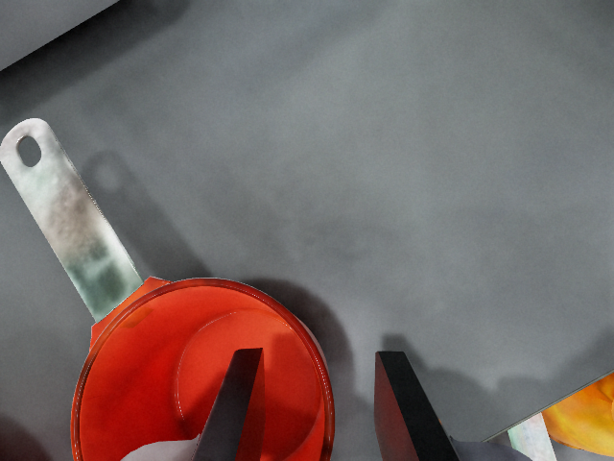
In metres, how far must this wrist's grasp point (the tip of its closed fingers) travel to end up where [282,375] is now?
0.024

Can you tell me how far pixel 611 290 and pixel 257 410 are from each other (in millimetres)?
102

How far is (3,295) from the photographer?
13.9cm

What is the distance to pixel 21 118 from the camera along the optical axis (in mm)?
153

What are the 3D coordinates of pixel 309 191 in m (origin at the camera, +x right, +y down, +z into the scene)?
(0.001, -0.013, 0.129)

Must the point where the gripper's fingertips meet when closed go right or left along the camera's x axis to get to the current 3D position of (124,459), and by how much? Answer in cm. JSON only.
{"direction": "left", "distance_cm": 3.1}

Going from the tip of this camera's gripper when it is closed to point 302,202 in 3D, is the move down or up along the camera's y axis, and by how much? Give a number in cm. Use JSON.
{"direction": "up", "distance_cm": 4.6}

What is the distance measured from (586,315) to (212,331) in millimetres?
107

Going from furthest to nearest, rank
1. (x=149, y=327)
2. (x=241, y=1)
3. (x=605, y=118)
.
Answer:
(x=241, y=1), (x=605, y=118), (x=149, y=327)

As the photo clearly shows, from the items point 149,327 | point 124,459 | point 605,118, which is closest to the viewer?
point 124,459

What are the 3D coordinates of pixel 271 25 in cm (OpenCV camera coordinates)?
(-1.3, -7.5, 14.4)

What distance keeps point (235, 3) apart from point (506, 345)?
0.487ft

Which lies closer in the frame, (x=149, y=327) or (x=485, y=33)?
(x=149, y=327)

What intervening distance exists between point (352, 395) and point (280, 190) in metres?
0.067

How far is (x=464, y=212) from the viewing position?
0.121 m

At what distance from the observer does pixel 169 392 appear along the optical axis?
117mm

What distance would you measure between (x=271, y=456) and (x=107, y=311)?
0.199 feet

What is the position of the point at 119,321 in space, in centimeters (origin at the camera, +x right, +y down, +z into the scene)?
(-4.2, 2.0, 8.9)

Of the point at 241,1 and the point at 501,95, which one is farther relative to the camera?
the point at 241,1

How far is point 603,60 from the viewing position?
12.4cm

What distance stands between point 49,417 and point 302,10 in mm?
163

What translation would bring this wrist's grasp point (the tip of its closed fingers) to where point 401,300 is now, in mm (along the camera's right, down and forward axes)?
(25, -16, 24)

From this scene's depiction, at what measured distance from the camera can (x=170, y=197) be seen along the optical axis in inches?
5.37

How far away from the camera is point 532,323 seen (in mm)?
112

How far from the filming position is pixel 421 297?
0.118 meters

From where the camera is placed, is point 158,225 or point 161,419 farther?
point 158,225

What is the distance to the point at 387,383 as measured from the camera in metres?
0.079
